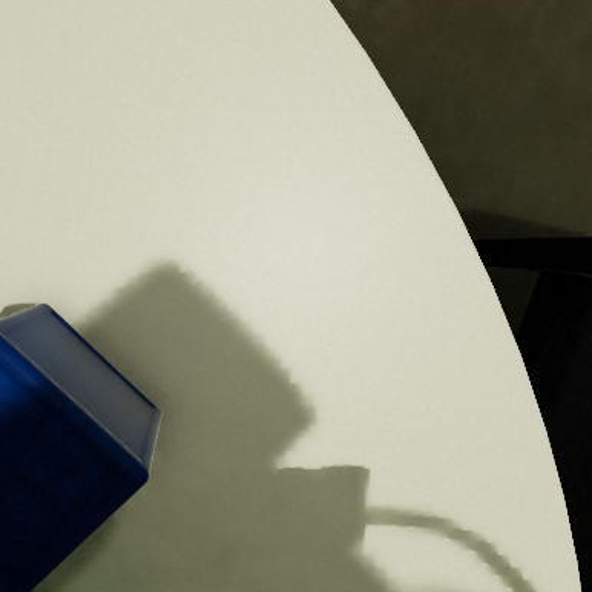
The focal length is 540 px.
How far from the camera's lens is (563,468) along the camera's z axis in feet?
2.389

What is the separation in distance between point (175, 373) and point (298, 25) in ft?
0.346

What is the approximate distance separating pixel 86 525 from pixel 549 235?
962mm

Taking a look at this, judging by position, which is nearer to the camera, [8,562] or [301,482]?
[8,562]

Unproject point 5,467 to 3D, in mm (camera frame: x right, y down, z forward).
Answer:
(-68, 40, 111)

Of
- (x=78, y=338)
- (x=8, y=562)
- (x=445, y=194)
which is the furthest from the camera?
(x=445, y=194)

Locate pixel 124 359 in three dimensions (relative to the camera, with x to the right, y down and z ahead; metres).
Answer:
(-0.055, 0.021, 0.165)

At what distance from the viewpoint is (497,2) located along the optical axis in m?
0.918

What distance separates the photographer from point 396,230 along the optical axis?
0.177 metres

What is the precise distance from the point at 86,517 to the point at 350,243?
110 millimetres

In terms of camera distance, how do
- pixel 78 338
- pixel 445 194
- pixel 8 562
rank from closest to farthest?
pixel 8 562, pixel 78 338, pixel 445 194

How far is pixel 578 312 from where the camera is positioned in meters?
0.710

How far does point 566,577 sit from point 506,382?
0.076 m

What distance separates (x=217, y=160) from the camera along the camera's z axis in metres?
0.166

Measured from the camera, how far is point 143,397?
16.3 cm

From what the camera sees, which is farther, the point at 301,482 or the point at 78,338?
the point at 301,482

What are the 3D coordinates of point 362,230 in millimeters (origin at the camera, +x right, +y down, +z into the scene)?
(18, -18, 175)

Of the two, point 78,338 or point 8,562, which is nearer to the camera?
point 8,562

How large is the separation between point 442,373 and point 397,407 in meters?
0.017

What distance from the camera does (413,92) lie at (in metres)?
0.908

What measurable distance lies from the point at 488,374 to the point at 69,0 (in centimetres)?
16.7

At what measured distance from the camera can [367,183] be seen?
6.86 inches

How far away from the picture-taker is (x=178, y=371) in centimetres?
16.9
